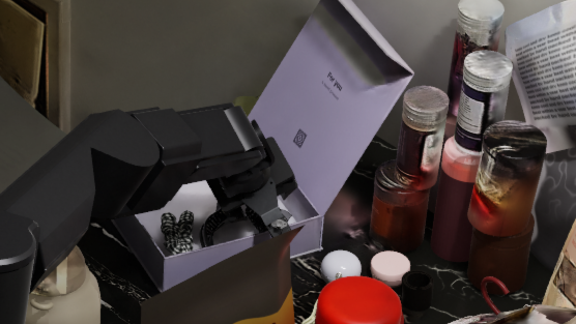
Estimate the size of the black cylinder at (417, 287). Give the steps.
True size ≈ 5.2 cm
Edge pixels: (417, 270), (417, 311)
Apparent size = 311 - 270 = 41 px
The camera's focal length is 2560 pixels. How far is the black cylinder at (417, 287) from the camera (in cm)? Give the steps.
Depth = focal length · true size / apparent size = 2560 · 5.2 / 41 = 324.7 cm
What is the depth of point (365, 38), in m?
3.308
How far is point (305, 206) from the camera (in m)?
3.336
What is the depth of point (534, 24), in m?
3.199
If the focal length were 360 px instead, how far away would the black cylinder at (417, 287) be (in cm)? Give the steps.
Depth = focal length · true size / apparent size = 360 · 5.2 / 41 = 45.7 cm
